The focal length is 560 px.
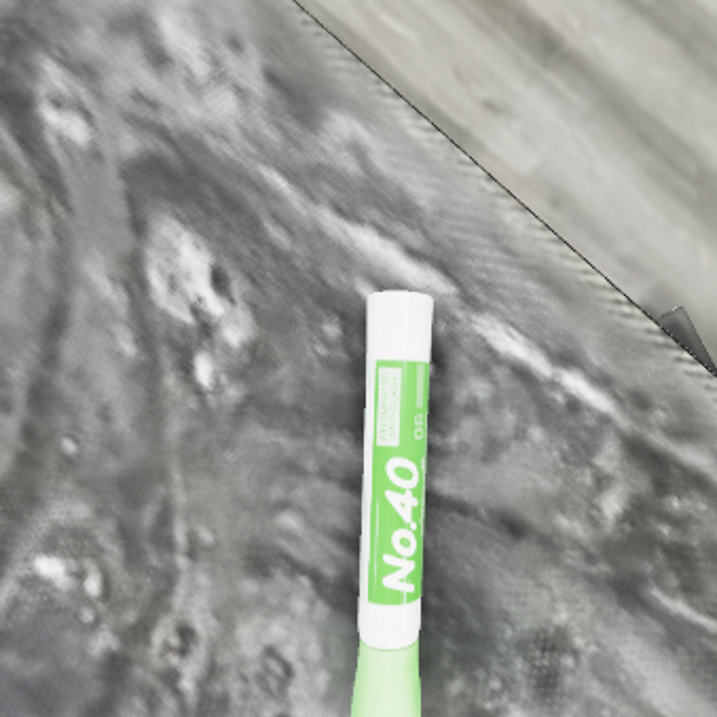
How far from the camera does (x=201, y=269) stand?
0.579ft

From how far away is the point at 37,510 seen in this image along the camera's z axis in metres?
0.179

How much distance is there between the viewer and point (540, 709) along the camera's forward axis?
155mm

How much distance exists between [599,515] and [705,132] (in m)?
1.247

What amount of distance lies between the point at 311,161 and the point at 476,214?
53 mm

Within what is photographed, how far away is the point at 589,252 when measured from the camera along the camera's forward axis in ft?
3.608

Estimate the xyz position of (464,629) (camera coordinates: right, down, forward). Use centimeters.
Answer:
(3.2, 7.7, 15.9)

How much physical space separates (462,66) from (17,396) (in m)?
1.207

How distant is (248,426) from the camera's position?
0.563ft

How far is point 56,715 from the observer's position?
6.86 inches

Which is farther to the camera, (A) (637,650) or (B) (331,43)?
(B) (331,43)

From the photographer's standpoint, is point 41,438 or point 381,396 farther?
point 41,438

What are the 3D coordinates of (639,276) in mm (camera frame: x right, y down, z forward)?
(583, -169, 1082)

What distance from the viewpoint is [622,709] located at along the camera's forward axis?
152mm

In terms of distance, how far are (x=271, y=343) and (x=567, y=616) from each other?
11.6 cm

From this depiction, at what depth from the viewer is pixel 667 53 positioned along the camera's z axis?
110.0cm
